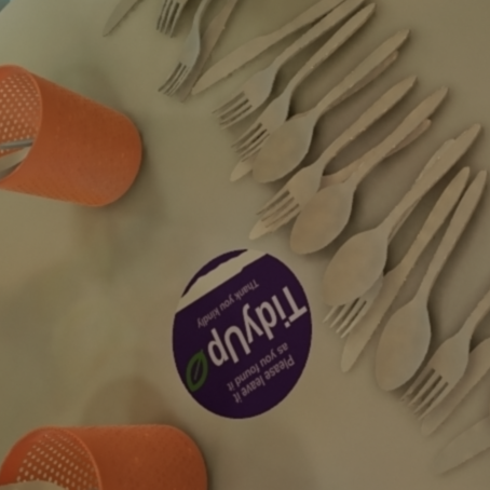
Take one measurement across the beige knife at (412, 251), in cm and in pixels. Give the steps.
Real size ≈ 15.5 cm
Edges: (341, 364), (467, 166)
Size in the image = √((467 − 341)² + (364 − 166)²) = 235 px
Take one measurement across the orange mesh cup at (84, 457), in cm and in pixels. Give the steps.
Real size ≈ 12.6 cm
Edges: (5, 457), (201, 457)
Size in the image = 201 − 5 = 196 px
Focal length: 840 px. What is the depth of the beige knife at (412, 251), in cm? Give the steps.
Depth = focal length × real size / size in the image = 840 × 15.5 / 235 = 55.4 cm
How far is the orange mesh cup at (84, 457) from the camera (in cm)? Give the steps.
Depth = focal length × real size / size in the image = 840 × 12.6 / 196 = 54.0 cm
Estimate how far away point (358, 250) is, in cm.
55.2
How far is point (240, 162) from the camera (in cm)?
62.5
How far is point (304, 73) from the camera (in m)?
0.601
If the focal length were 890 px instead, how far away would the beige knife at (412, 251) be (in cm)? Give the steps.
Depth = focal length × real size / size in the image = 890 × 15.5 / 235 = 58.7 cm
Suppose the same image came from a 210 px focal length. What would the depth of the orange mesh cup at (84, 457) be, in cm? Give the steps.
Depth = focal length × real size / size in the image = 210 × 12.6 / 196 = 13.5 cm
